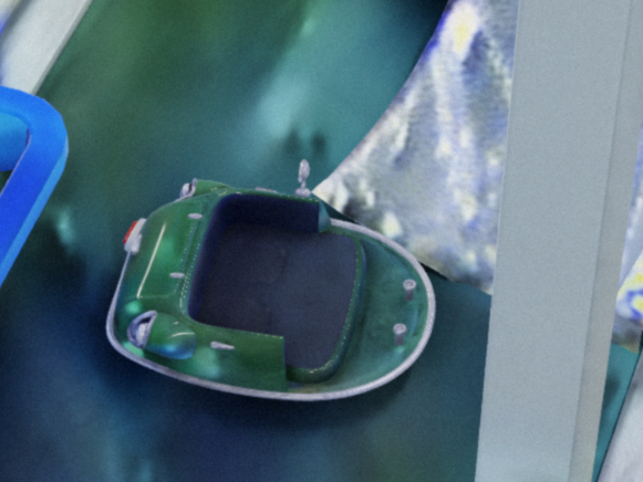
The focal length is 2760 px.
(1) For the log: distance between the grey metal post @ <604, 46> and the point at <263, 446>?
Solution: 2.2 feet.
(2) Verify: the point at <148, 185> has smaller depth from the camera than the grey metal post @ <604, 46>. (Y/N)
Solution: N.
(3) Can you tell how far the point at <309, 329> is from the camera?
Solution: 5.1 feet.
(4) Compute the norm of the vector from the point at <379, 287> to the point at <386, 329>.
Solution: 0.1 feet.
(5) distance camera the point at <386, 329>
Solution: 5.1 feet.
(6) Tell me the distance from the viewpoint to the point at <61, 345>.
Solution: 5.2 feet.
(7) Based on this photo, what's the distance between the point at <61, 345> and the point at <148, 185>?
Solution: 0.5 feet.
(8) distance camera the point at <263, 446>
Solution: 5.0 feet.
